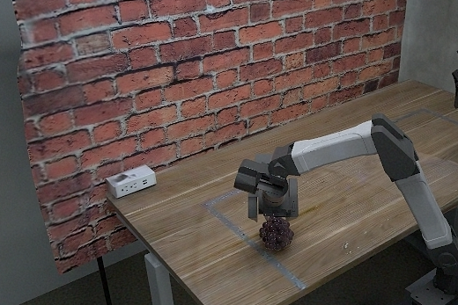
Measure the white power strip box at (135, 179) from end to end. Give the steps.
Physical span ~ 15.4 cm
Endpoints: (108, 189), (154, 173)
Span in pixels = sqrt((154 - 108)**2 + (189 - 173)**2) = 49 px
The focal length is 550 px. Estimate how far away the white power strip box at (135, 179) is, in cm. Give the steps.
Depth = focal length * physical span / span in pixels = 550 * 15.4 / 49 = 172.9 cm
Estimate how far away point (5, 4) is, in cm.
204.4
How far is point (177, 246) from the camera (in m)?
1.504
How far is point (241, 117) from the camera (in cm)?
200.1
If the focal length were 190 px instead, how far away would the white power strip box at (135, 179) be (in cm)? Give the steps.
Depth = focal length * physical span / span in pixels = 190 * 15.4 / 49 = 59.7 cm
